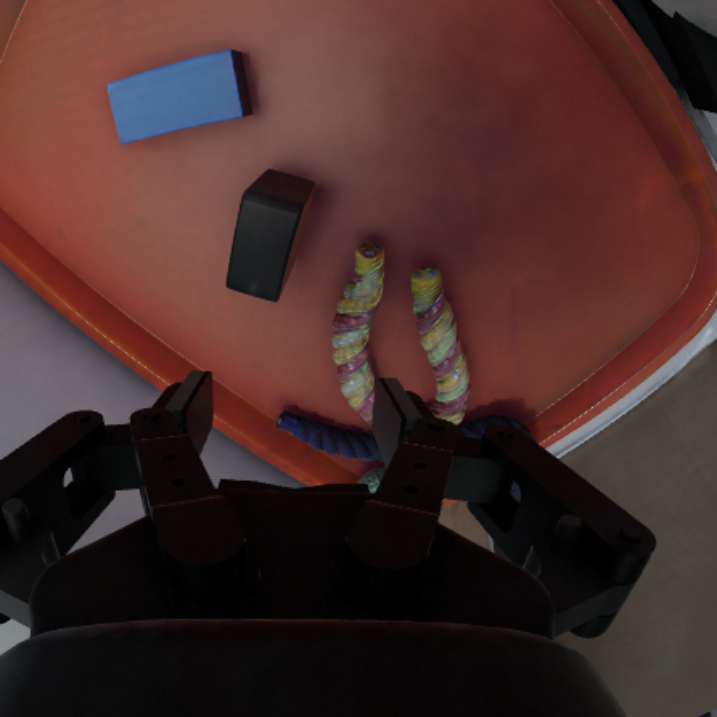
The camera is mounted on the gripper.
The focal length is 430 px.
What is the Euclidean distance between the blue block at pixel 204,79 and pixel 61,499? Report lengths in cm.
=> 15 centimetres
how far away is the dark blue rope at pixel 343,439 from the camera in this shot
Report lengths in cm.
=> 25 centimetres
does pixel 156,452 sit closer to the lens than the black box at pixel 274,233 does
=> Yes
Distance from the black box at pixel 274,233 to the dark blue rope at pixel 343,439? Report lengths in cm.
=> 14 centimetres
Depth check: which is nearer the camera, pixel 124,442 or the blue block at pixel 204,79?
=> Pixel 124,442
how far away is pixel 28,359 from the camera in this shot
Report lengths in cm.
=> 18 centimetres
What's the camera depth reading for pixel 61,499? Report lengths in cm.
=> 8 centimetres
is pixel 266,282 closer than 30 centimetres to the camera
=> Yes
